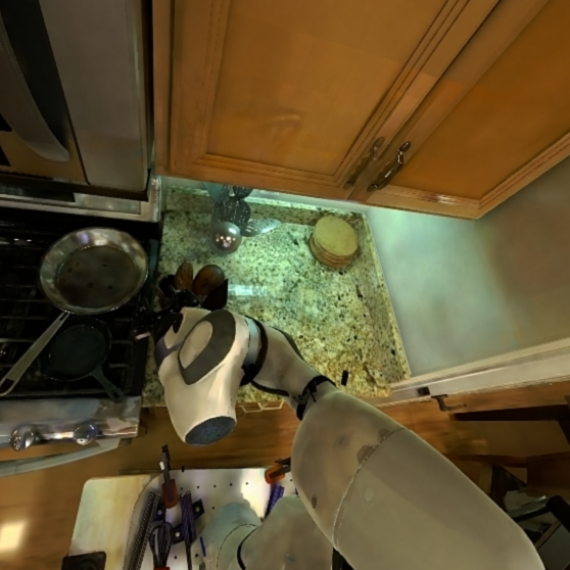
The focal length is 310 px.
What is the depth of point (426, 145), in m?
0.535
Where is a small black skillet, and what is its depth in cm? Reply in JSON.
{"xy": [93, 341], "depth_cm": 79.9}
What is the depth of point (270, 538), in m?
0.435
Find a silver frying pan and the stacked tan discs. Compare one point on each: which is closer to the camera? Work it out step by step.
Silver frying pan: pixel (106, 284), depth ≈ 88.3 cm
Stacked tan discs: pixel (327, 227), depth ≈ 116.1 cm
Depths: 88.3 < 116.1
Closer: silver frying pan
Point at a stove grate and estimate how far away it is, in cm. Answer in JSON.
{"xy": [17, 336], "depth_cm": 76.9}
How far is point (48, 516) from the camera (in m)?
1.264
